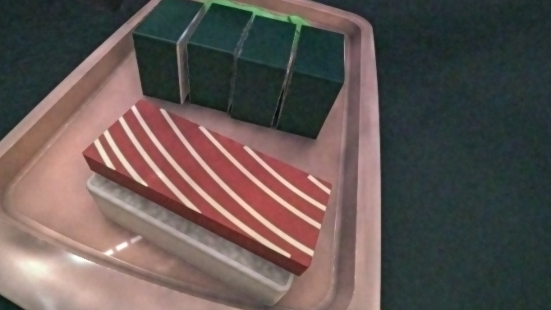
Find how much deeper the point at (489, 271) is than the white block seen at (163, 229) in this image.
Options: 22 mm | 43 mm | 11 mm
43 mm
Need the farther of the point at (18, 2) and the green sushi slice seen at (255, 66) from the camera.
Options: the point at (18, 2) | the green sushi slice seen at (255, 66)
the point at (18, 2)
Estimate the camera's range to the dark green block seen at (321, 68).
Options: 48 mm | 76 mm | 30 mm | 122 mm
122 mm
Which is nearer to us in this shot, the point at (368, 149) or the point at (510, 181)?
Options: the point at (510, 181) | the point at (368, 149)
the point at (368, 149)
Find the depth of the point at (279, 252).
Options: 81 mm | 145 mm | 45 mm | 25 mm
81 mm
